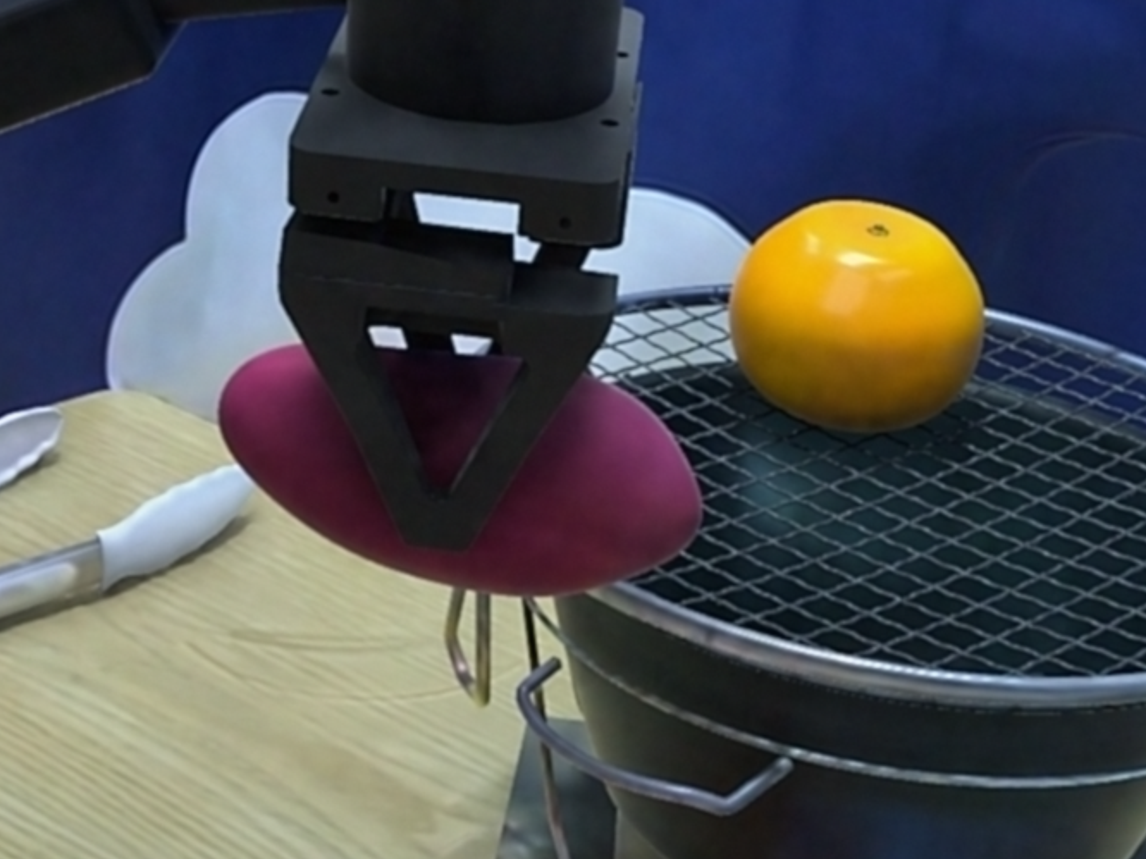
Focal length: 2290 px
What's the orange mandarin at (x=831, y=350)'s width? Probably around 3.0 inches.
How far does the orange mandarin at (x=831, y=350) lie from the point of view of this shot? Somewhere near 25.7 inches.
